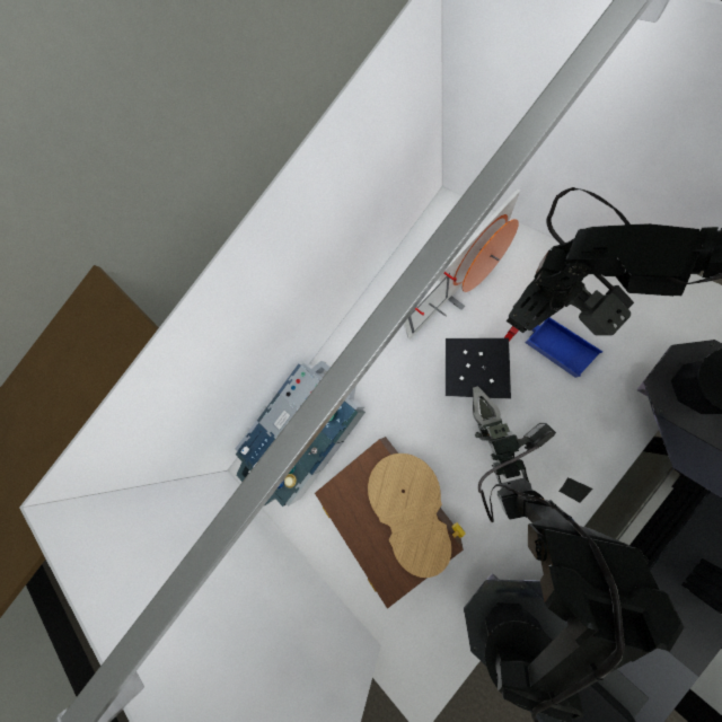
Operator: how far apart the figure-eight board near column 421, row 544 and the round plate near column 498, row 240
A rough figure will do.
Robot: 70 centimeters
Operator: Where along the depth axis is the square plate near column 464, row 387, counting from the camera? A rough figure will do.
Robot: 65 centimeters
Operator: I'd like to know the width of the figure-eight board near column 421, row 544. A rough figure will do.
Robot: 13 centimeters
Operator: Please compute the straight-line distance between the scoop near column 577, row 361 and the case near column 354, row 502. A rough figure will do.
Robot: 64 centimeters
